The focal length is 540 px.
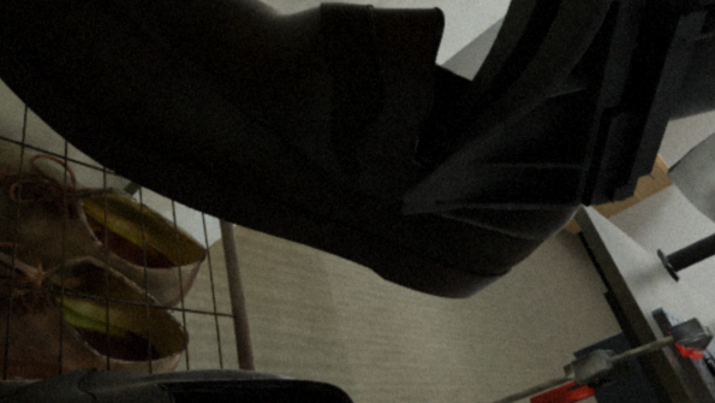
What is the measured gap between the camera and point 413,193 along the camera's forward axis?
0.801 ft

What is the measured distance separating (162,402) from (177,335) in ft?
1.012

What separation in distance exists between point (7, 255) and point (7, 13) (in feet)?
1.211

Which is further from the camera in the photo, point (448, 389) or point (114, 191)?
point (448, 389)

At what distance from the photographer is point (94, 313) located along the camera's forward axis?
20.42 inches

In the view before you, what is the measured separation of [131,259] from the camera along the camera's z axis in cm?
58.3

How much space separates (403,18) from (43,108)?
6.02 inches

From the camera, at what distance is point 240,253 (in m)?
1.255

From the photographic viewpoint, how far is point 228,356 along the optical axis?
1073 millimetres

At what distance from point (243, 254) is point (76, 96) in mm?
1076

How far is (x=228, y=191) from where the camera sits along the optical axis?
231 millimetres

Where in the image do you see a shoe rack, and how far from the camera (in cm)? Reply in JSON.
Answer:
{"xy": [244, 360], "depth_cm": 41.0}

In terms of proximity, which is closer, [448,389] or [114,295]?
[114,295]

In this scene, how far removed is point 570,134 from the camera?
23.3cm

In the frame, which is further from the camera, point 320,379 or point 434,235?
point 320,379

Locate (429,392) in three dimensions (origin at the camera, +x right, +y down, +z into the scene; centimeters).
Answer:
(20.5, 54.3, 152.8)

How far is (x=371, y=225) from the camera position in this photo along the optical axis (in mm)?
259

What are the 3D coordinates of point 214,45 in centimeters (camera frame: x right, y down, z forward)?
(-6.0, -6.5, 22.5)
